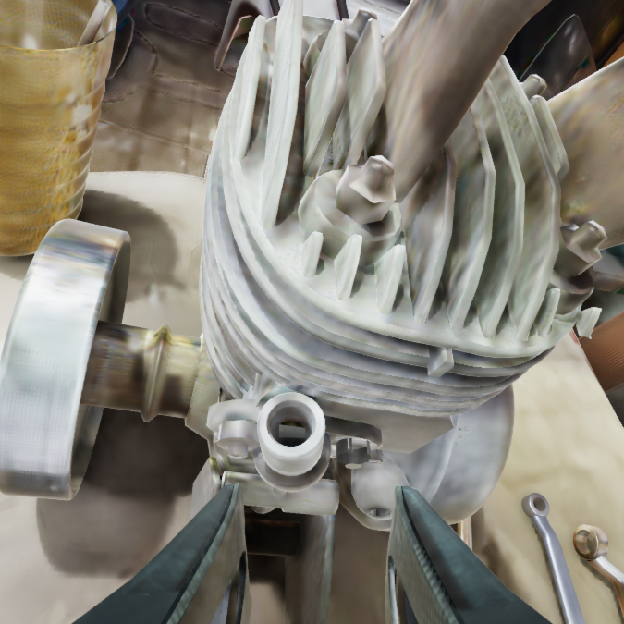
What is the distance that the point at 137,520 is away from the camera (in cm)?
27.3

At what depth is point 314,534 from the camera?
0.812 feet

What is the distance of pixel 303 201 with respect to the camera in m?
0.118

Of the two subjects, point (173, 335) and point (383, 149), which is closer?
point (383, 149)

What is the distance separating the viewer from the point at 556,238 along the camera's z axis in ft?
0.391

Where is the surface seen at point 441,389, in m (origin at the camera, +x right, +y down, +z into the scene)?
(0.034, 0.020, 0.131)

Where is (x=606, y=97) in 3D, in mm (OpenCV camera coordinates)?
(79, -57, 137)

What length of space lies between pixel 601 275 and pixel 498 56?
88.8cm

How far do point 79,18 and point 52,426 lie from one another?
10.16 inches

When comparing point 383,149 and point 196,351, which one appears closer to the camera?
point 383,149

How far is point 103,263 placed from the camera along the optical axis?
0.206m

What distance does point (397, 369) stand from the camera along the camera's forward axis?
129 millimetres

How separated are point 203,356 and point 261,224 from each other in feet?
0.470

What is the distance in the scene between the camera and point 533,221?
126 millimetres

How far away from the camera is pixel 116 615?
55 mm

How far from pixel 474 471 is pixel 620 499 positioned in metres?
0.245

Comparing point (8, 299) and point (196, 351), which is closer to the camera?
point (196, 351)
